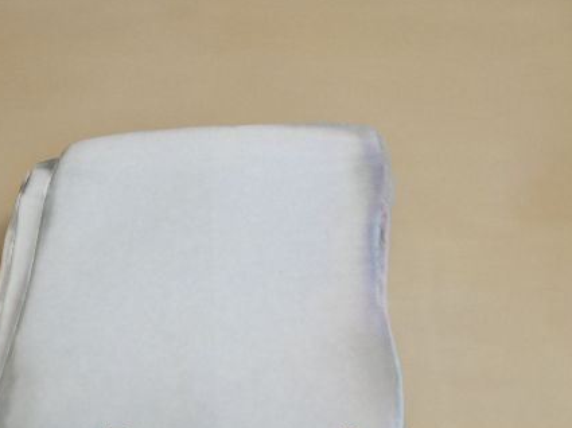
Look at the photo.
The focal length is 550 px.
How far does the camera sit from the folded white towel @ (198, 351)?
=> 0.206 m
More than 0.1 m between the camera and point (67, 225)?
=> Yes
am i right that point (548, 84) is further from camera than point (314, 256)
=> Yes
